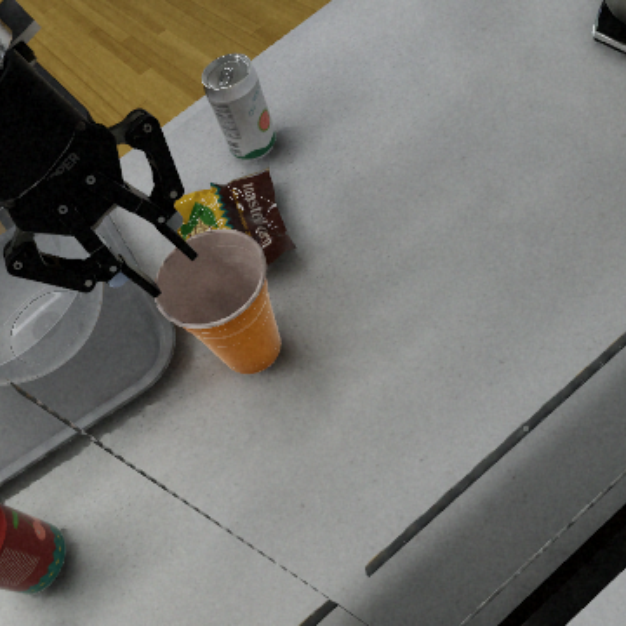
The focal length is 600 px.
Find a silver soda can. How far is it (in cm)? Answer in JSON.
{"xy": [225, 75], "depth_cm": 61.3}
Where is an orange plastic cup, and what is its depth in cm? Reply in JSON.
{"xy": [228, 327], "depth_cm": 44.9}
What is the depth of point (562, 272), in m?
0.507
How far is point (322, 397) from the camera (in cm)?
51.1
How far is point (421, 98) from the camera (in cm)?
65.8
